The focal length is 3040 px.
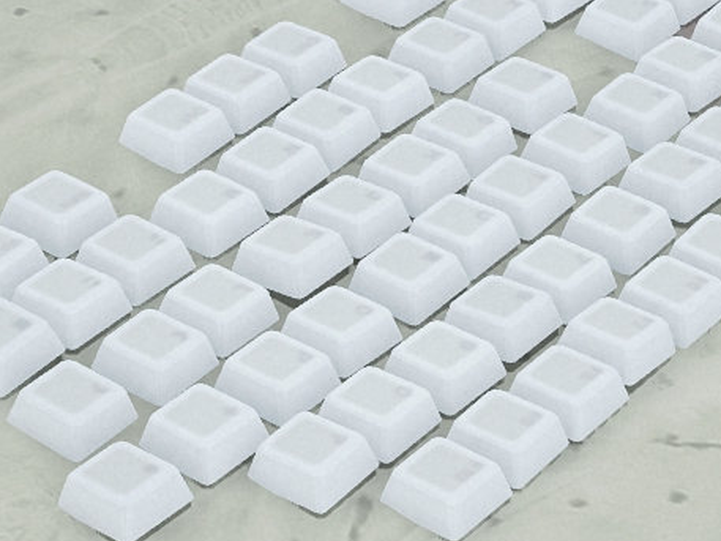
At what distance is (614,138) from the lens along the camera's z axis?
0.57m

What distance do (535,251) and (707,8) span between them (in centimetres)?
9.9

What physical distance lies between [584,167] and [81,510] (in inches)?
5.11

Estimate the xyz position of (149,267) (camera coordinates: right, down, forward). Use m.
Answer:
(-0.037, -0.001, 0.528)

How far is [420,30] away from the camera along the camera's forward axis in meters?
0.59

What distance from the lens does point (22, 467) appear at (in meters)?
0.49

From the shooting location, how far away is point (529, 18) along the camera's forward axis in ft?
1.97

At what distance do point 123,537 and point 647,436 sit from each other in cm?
9.3

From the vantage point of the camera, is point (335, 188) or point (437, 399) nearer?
point (437, 399)

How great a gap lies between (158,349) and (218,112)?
0.07 metres

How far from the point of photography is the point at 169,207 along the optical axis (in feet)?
1.78

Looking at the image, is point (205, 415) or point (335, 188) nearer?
point (205, 415)

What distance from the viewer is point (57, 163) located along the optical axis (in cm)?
55.9

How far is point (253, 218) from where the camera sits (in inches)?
21.49

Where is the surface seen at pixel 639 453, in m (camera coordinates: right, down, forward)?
(0.047, 0.031, 0.509)

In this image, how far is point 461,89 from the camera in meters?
0.59

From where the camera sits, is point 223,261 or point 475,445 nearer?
point 475,445
